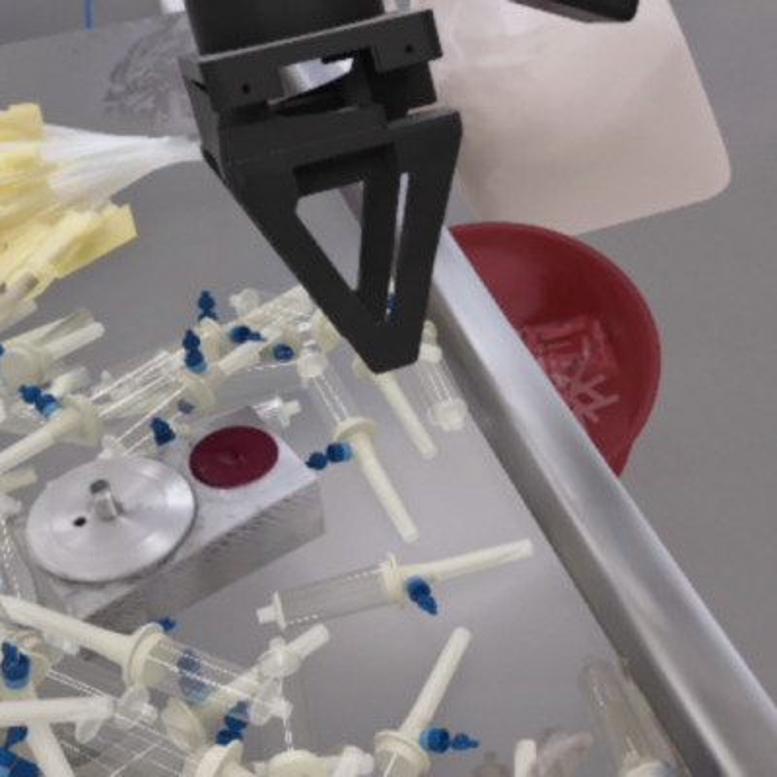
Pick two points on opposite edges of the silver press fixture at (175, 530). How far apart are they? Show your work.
True size ≈ 5.6 cm
Edge pixels: (140, 454), (207, 598)
Size in pixels = √((207 - 140)² + (598 - 454)²) = 159 px
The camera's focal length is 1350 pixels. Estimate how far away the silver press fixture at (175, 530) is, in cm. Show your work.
Distance from the camera = focal length · true size / size in pixels = 1350 · 5.6 / 159 = 47.5 cm
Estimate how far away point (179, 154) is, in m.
0.635
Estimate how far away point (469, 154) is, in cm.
183.2
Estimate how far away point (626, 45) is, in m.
1.833
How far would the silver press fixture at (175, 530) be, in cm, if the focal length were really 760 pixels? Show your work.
Distance from the camera = focal length · true size / size in pixels = 760 · 5.6 / 159 = 26.8 cm
